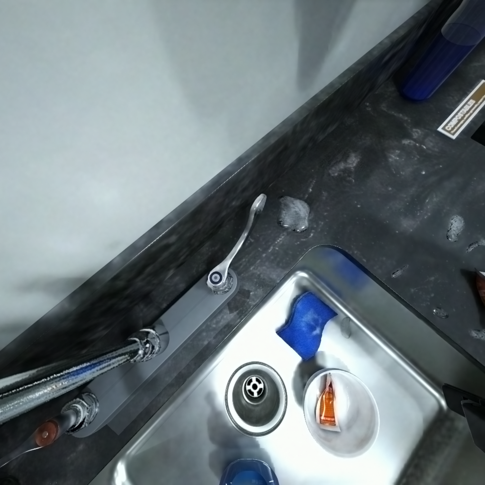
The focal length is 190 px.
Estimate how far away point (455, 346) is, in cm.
25.3
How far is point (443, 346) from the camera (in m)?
0.276
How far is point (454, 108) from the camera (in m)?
0.370
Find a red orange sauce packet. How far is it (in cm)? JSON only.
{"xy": [325, 409], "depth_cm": 34.0}
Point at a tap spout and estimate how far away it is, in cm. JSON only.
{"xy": [36, 387], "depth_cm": 9.4}
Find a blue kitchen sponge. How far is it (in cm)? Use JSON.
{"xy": [307, 324], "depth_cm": 37.6}
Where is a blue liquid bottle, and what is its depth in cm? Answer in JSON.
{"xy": [463, 38], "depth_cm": 28.5}
